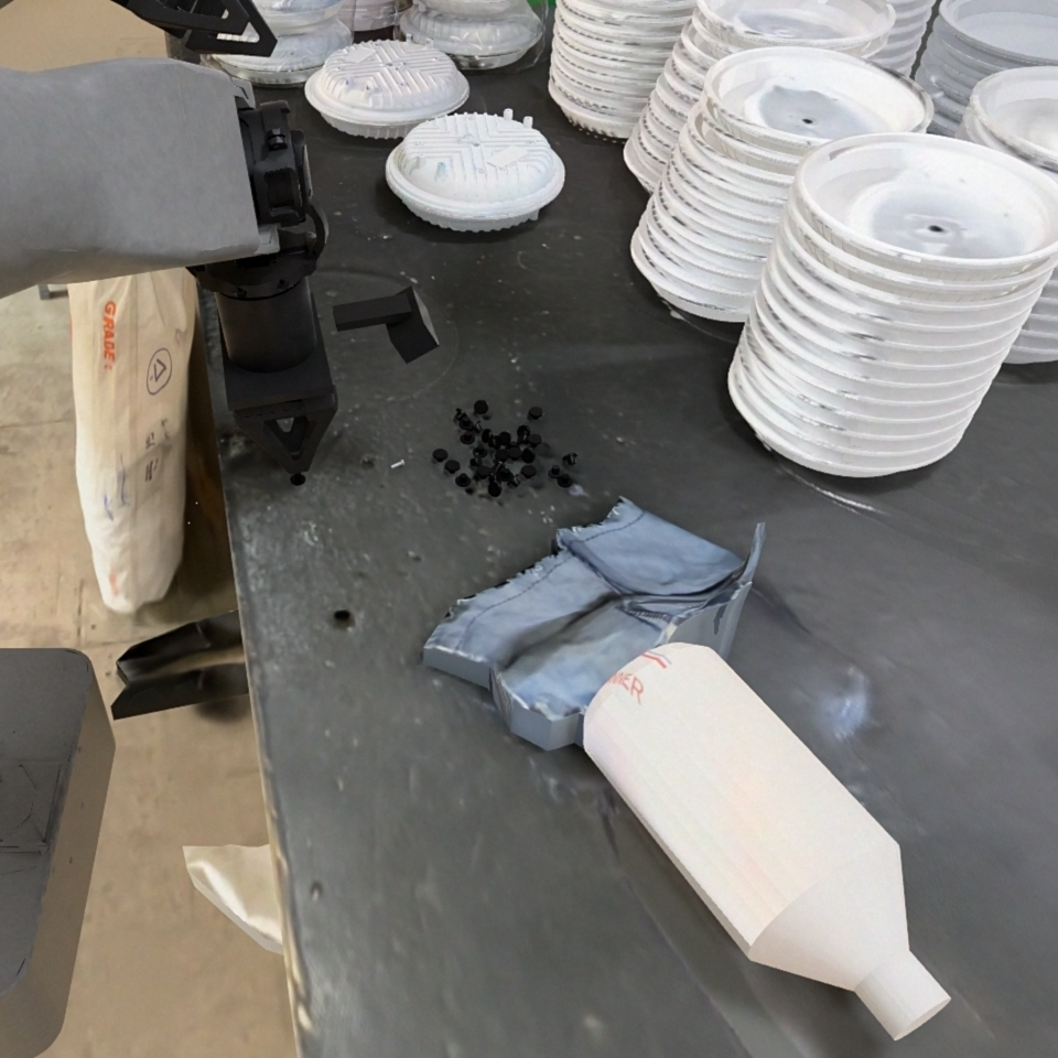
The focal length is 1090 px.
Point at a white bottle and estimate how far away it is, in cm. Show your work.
Position in the image: (734, 848)
Edges: (682, 873), (822, 763)
Apparent size = √((822 - 682)² + (873 - 763)²) = 178 px
True size ≈ 8.5 cm
Distance from the camera = focal length · true size / apparent size = 1090 · 8.5 / 178 = 52.1 cm
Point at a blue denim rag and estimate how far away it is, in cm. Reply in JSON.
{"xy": [626, 561], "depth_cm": 70.7}
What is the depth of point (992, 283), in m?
0.644
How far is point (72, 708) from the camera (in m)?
1.484
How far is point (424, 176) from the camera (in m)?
0.985
